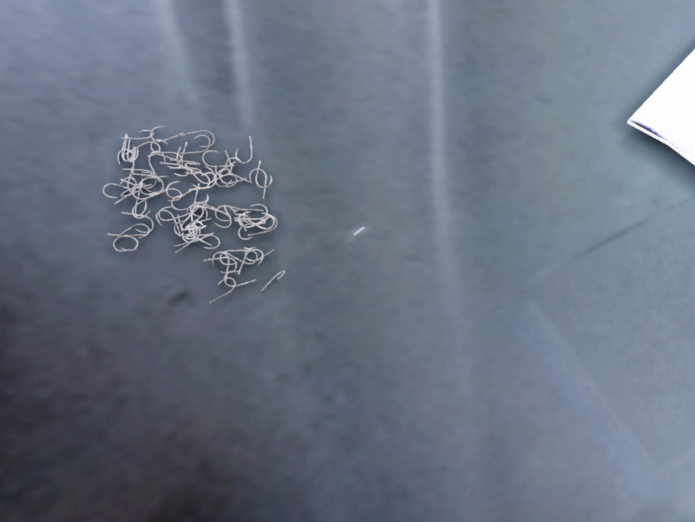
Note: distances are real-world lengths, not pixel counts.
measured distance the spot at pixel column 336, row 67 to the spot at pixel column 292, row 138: 43 mm
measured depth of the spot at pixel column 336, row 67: 1023 mm
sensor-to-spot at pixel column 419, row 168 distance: 1001 mm
